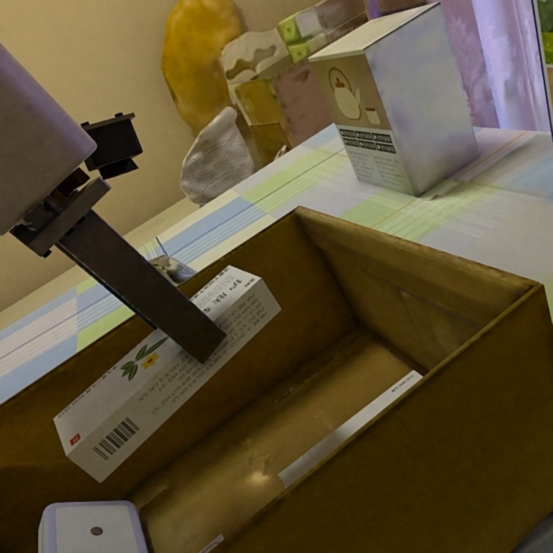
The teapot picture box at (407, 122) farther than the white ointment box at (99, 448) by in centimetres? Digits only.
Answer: 30.5
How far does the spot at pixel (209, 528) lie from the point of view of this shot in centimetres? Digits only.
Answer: 31.0
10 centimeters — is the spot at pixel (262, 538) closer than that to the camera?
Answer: no
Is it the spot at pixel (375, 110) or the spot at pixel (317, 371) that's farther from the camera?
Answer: spot at pixel (375, 110)
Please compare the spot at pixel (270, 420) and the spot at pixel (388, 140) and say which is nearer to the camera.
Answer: spot at pixel (270, 420)
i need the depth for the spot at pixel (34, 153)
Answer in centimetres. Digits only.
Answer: 13.8
